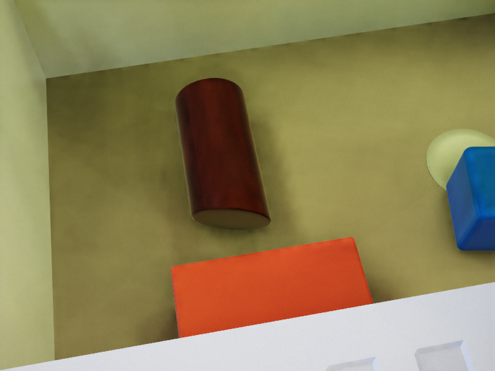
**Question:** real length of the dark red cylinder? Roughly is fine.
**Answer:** 6 cm

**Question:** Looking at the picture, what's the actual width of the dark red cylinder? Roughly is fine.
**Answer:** 3 cm

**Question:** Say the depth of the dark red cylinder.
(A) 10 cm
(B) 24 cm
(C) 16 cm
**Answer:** B

